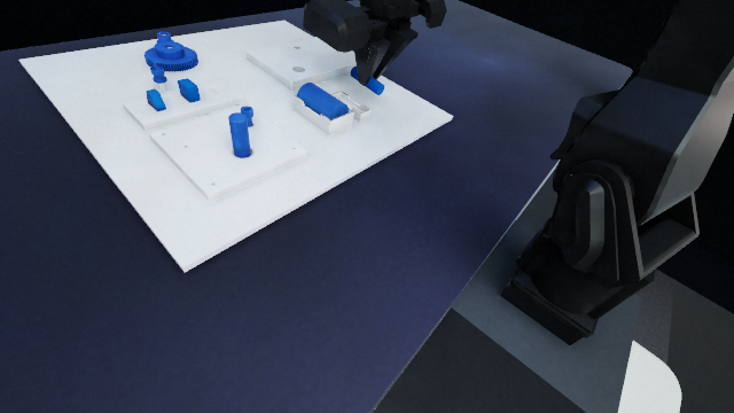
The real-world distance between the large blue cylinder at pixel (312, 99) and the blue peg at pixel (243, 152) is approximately 112 millimetres.
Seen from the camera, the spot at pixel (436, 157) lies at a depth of 403 millimetres.
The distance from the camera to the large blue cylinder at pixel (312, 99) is 386 millimetres.
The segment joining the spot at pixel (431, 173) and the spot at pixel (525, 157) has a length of 148 millimetres.
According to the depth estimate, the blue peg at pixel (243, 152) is 321 millimetres from the camera.
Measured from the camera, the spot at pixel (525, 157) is 436 millimetres away.
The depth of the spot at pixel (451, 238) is 316 millimetres.
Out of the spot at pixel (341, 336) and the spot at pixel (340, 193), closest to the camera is the spot at pixel (341, 336).
